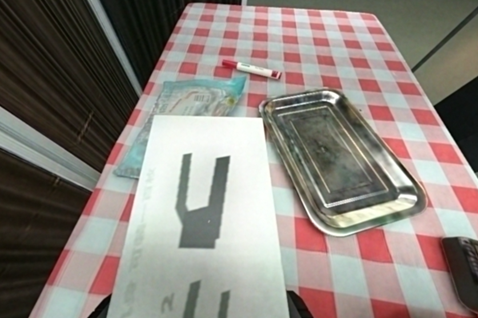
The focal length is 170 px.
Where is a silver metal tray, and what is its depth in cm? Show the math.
Location: (336, 139)
Opposite edges: (312, 89), (377, 227)
Apparent span = √((377 - 312)² + (227 - 89)²) = 153 px
Real span ≈ 25.8 cm
Depth = focal length · real span / apparent span = 170 · 25.8 / 153 = 28.7 cm
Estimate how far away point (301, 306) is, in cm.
7.2
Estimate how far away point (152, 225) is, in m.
0.072
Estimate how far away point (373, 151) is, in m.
0.293
